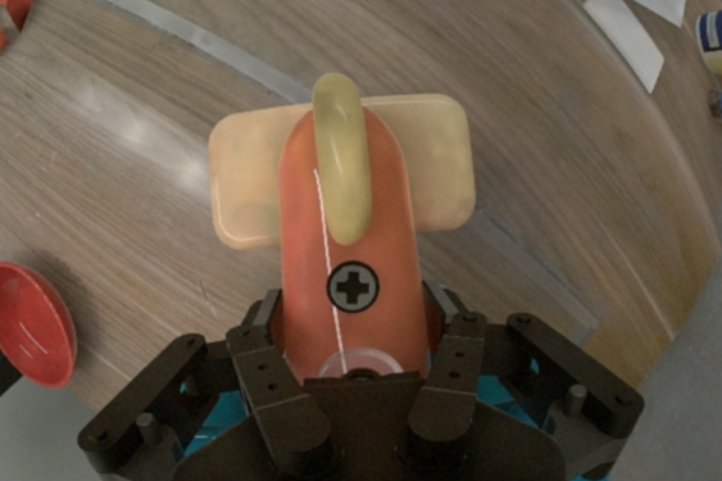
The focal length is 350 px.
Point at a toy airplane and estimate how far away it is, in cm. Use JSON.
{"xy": [395, 172], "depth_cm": 11.7}
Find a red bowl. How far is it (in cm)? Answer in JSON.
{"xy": [40, 318], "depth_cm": 31.9}
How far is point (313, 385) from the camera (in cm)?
8.4
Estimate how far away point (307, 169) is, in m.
0.113
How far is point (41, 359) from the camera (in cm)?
32.0
